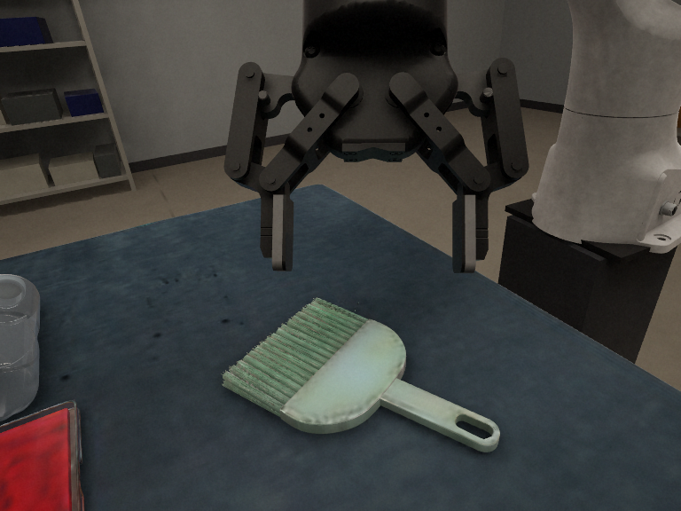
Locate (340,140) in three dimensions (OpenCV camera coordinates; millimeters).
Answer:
(0, -57, 213)

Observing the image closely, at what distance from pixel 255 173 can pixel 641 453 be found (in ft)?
0.942

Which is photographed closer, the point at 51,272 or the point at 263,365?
the point at 263,365

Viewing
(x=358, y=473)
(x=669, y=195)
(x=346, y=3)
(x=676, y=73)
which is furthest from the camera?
(x=669, y=195)

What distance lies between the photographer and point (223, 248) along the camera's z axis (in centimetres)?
54.6

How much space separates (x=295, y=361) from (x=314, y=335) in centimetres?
3.4

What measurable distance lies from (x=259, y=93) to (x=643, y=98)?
15.97 inches

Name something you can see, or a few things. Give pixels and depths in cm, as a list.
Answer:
- light green hand brush [326, 383]: 32.0 cm

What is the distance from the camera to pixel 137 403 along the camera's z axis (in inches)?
12.94

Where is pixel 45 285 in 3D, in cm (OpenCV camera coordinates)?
(-33.8, 3.4, 49.3)

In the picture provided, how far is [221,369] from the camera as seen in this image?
355 millimetres

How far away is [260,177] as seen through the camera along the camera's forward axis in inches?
8.38

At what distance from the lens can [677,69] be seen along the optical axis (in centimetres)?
41.3

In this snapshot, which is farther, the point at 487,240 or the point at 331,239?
the point at 331,239

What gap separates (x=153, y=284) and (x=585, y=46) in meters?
0.523

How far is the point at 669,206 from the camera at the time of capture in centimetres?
47.7

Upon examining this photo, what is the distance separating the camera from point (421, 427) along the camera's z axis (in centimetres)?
29.4

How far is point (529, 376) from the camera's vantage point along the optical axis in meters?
0.328
